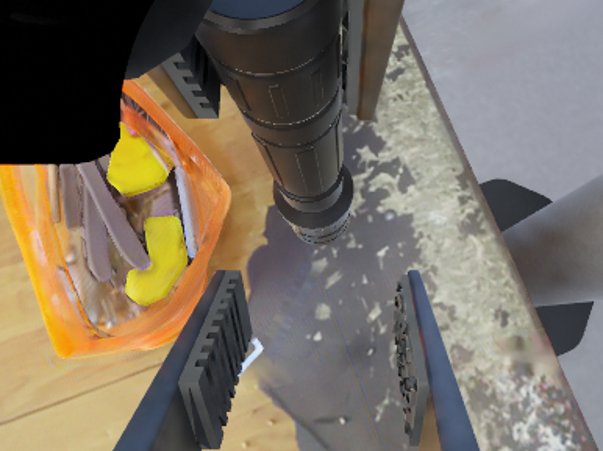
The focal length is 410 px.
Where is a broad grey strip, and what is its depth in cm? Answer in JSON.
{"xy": [96, 247], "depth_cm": 26.6}
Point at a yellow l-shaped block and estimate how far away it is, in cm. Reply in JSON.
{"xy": [147, 286], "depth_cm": 25.7}
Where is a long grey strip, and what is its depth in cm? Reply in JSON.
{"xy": [121, 225], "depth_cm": 26.3}
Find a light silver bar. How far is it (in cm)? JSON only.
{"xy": [183, 194], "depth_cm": 27.0}
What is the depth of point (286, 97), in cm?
7.6
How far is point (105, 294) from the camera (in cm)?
26.3
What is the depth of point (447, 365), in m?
0.085
